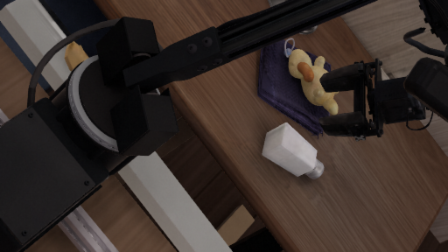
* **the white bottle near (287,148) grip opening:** 40 millimetres
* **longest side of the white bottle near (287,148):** 78 millimetres
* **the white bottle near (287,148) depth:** 1048 millimetres
